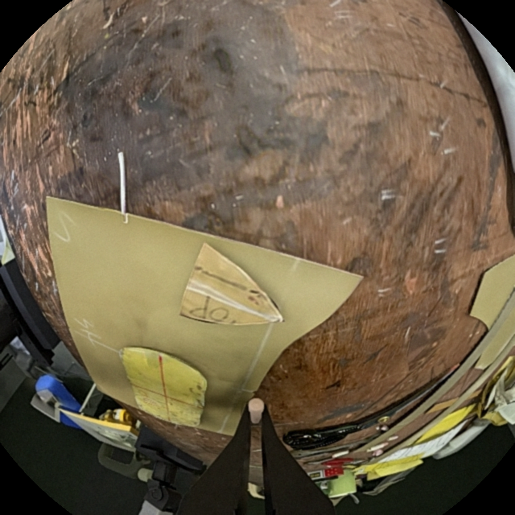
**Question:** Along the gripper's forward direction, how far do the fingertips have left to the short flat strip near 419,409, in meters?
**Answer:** 0.093 m.

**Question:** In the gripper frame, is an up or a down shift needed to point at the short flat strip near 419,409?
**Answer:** Down.

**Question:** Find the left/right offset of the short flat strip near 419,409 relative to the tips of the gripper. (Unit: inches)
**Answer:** Right: 9.7 in.

